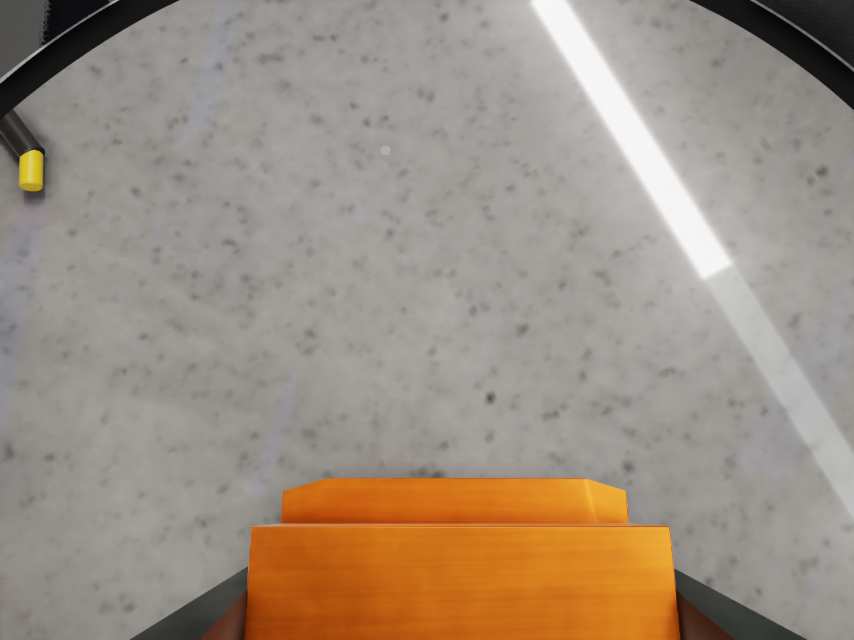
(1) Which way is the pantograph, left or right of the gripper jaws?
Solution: left
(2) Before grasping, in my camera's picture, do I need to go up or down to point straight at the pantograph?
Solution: up
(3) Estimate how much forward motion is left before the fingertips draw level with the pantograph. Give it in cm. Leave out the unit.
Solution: 7.7
